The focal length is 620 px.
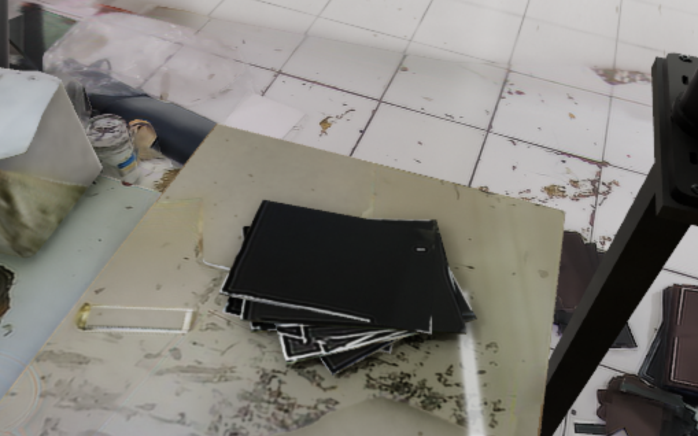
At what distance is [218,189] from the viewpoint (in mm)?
431

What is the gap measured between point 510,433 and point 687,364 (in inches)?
40.22

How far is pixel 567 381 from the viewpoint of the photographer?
0.77m

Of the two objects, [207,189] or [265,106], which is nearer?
[207,189]

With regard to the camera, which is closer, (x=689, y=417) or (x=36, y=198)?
(x=36, y=198)

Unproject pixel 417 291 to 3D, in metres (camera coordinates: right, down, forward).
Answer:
(0.041, 0.044, 0.368)

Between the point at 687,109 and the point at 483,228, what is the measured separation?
207 millimetres

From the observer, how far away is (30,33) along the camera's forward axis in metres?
1.78

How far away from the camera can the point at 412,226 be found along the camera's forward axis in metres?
0.40

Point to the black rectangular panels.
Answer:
(298, 247)

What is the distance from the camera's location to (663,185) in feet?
1.50

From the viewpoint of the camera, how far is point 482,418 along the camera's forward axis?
0.33 metres

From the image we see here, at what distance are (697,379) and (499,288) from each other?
969mm

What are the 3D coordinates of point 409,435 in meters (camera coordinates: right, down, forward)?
(0.031, 0.113, 0.318)

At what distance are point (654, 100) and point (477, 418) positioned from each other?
364 mm

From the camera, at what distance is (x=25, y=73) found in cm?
38.9

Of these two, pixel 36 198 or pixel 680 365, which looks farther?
pixel 680 365

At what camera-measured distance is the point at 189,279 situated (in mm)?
377
